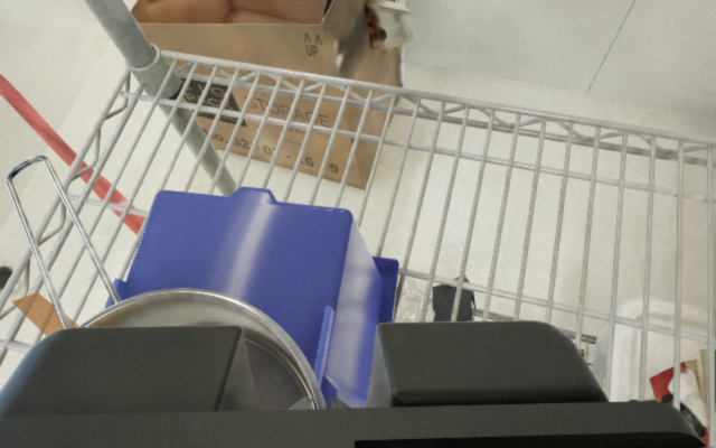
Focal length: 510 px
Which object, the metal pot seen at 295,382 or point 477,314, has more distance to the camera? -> point 477,314
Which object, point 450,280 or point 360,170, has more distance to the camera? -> point 360,170
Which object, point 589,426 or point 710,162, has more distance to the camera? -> point 710,162
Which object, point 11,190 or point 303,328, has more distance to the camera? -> point 303,328
